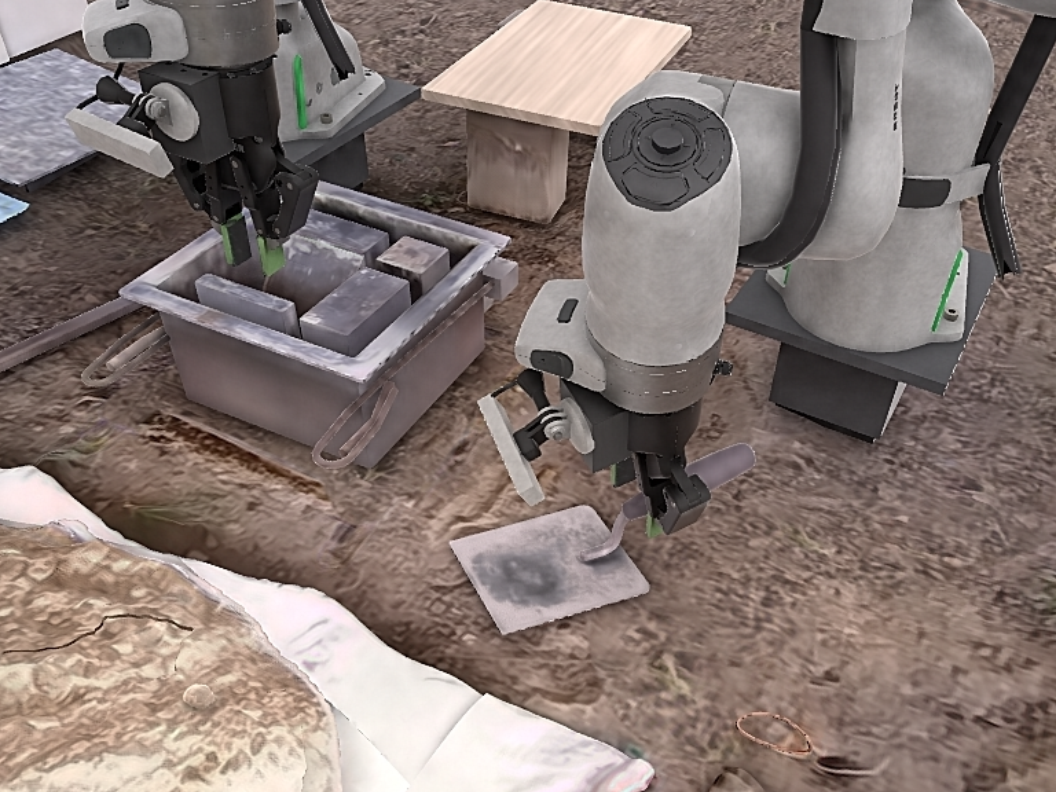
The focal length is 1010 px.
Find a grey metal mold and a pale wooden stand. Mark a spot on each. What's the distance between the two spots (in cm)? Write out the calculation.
Grey metal mold: pixel (334, 381), depth: about 83.0 cm
Pale wooden stand: pixel (550, 63), depth: about 121.1 cm
Difference in the image plane: about 45.7 cm
Depth difference = 121.1 - 83.0 = 38.1 cm
Straight-line distance = sqrt(difference in the image plane^2 + depth difference^2) = sqrt(45.7^2 + 38.1^2) = 59.5 cm
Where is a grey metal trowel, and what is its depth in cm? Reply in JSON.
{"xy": [538, 553], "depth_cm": 83.4}
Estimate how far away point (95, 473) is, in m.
0.86
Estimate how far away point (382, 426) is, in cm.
88.2
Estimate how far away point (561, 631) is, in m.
0.79
